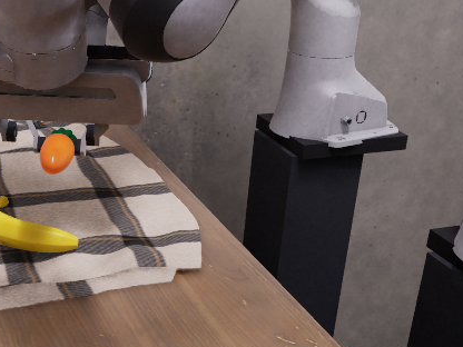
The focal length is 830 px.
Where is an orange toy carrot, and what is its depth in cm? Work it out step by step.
Location: (50, 157)
Opposite edges: (43, 144), (72, 158)
Apparent size = √((72 - 43)² + (158 - 144)²) = 32 px
Actual size ≈ 3.7 cm
Distance = focal length × actual size / apparent size = 830 × 3.7 / 32 = 96.0 cm
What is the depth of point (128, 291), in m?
0.967
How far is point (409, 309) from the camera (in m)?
2.381
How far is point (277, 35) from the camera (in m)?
1.915
